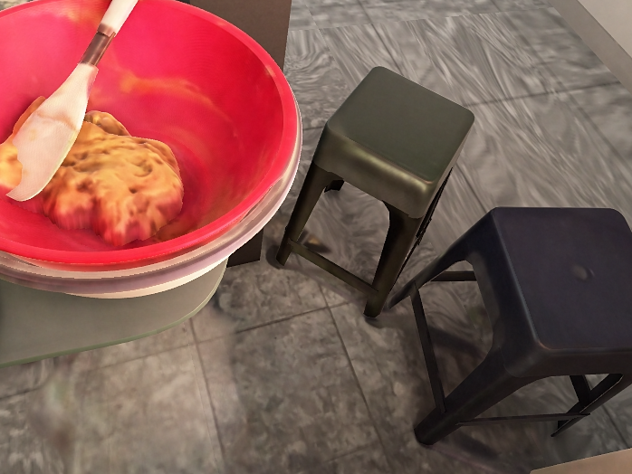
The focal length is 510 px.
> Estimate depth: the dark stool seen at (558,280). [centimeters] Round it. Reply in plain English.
Its depth is about 84 centimetres.
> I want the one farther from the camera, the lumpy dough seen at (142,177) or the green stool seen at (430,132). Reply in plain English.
Farther: the green stool
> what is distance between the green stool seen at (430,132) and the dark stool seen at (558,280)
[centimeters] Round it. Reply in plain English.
It comes to 35 centimetres.
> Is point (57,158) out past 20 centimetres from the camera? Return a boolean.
True
